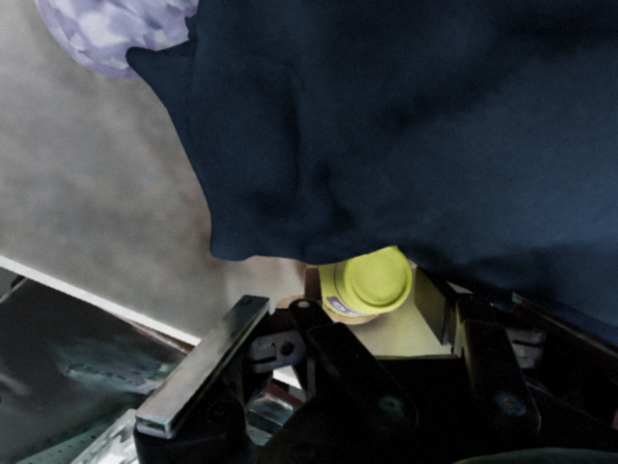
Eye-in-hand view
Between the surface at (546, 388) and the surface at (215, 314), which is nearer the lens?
The surface at (546, 388)
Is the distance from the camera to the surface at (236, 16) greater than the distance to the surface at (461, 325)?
No
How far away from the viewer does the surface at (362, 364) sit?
8.4 cm
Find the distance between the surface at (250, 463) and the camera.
7.3 cm
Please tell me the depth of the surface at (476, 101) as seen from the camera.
7.2 cm
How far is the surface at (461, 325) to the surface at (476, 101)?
7.2 cm
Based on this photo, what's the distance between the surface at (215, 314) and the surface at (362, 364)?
8.3 cm
